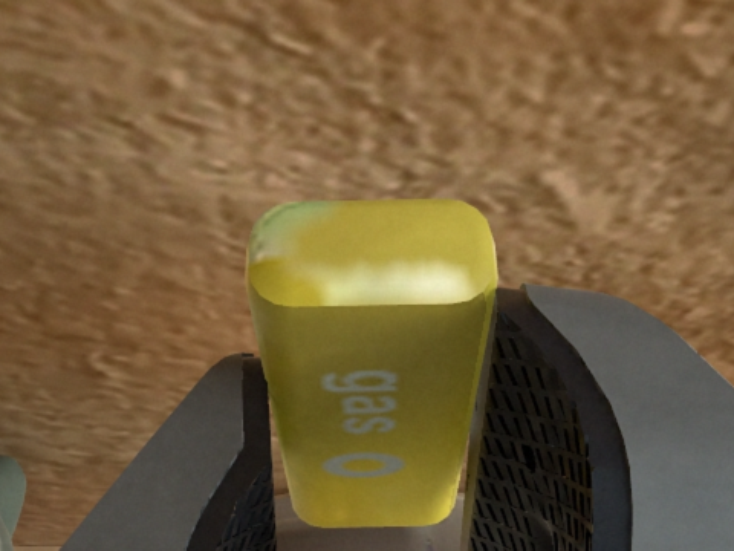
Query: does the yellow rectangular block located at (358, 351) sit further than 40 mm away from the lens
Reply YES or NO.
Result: YES.
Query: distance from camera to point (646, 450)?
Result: 74 mm.
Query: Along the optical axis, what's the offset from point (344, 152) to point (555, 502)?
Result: -60 mm.
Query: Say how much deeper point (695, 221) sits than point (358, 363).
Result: 63 mm.
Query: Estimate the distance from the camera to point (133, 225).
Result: 158 mm.
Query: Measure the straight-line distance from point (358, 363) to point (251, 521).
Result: 17 mm.
